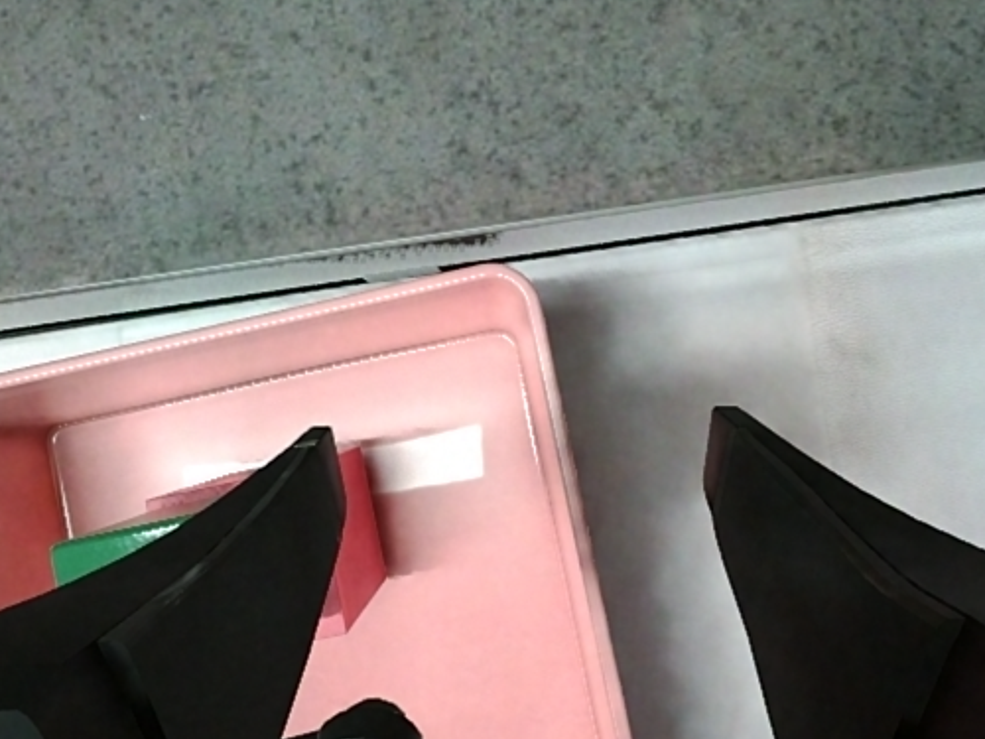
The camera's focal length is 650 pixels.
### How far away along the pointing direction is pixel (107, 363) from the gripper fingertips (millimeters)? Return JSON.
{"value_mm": 67}

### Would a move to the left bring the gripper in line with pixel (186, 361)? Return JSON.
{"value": true}

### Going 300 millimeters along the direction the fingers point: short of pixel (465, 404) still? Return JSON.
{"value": false}

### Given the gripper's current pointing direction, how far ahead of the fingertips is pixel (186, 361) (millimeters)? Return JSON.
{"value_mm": 85}

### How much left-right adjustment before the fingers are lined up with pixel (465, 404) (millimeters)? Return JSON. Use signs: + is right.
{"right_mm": -25}

